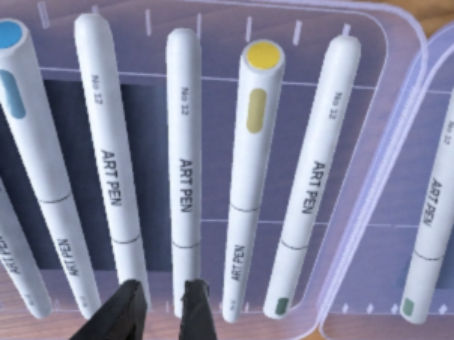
In the real world, how wide is the marker at <95, 62> in millimetres? Reply in plain English. Answer: The estimated width of the marker at <95, 62> is 11 millimetres.
how long is the thing, the marker at <95, 62>
Give it in millimetres. Reply in plain English. Answer: Tip to tip, the marker at <95, 62> measures about 77 millimetres.
